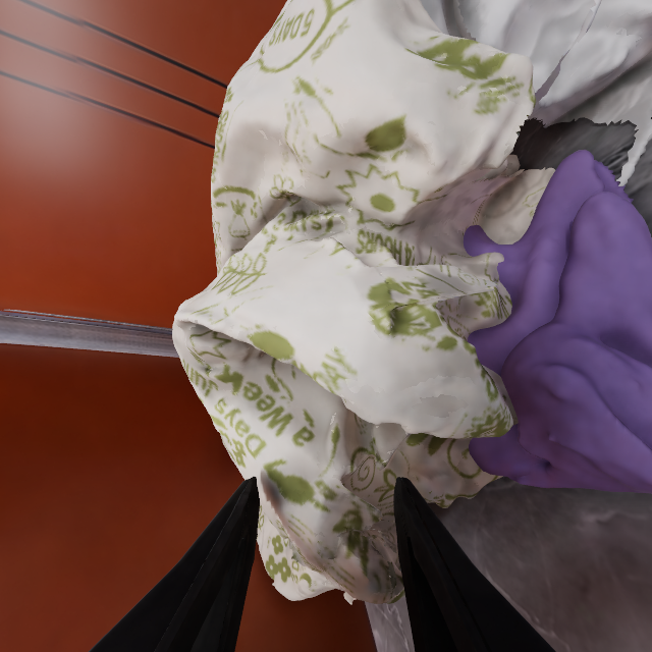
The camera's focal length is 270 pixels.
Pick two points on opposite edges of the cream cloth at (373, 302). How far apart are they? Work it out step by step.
Actual span ≈ 12.8 cm
Opposite edges: (214, 279), (502, 321)
Span in pixels = √((502 - 214)² + (321 - 279)²) = 291 px
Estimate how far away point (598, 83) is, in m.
0.107
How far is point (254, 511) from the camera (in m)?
0.088
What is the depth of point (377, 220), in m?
0.100
